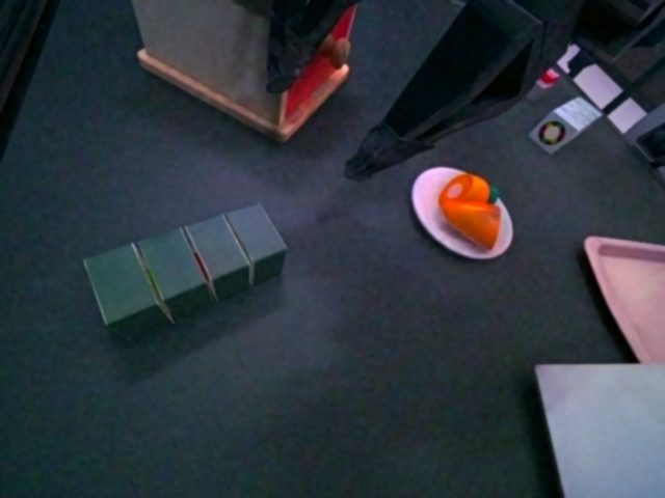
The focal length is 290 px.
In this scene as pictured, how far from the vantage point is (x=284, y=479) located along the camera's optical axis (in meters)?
0.146

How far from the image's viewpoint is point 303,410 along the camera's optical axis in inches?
6.41

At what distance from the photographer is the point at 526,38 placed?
81mm

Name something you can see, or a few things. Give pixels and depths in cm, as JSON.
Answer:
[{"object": "green block", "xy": [173, 245], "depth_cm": 15.1}]

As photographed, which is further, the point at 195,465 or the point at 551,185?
the point at 551,185

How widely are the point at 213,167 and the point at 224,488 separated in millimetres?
205

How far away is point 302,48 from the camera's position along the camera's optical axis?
14.9cm

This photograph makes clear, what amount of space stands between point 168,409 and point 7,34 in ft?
1.016

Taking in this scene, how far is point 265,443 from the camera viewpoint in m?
0.151

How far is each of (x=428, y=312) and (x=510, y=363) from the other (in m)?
0.069

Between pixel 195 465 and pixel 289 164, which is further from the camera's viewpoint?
pixel 289 164

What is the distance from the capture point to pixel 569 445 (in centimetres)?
15.9

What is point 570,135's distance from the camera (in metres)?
0.344

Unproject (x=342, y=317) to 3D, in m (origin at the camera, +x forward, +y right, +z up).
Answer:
(0.195, 0.007, -0.047)

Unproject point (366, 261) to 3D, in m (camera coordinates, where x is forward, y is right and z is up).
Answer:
(0.221, 0.026, -0.010)

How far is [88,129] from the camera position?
0.217 meters

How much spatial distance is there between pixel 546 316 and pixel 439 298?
9.8 centimetres

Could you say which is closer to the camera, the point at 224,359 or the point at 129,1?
the point at 224,359
